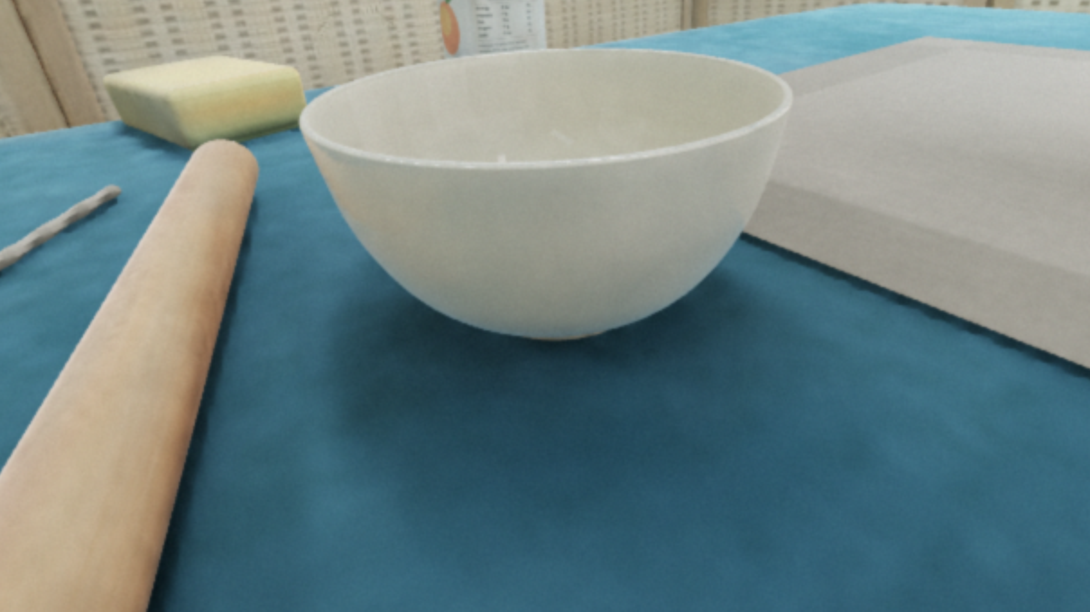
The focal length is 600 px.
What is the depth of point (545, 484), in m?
0.117
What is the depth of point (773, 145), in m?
0.127
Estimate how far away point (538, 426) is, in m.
0.131
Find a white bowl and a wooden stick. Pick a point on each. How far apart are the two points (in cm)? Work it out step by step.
White bowl: at (547, 141), depth ≈ 21.0 cm
Wooden stick: at (31, 542), depth ≈ 8.0 cm
Offset across the image ≈ 9.8 cm
Depth offset = 21.0 - 8.0 = 13.0 cm
Straight-line distance = √(offset across the image² + depth offset²) = √(9.8² + 13.0²) = 16.3 cm
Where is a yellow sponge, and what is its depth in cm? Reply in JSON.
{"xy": [161, 107], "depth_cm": 31.3}
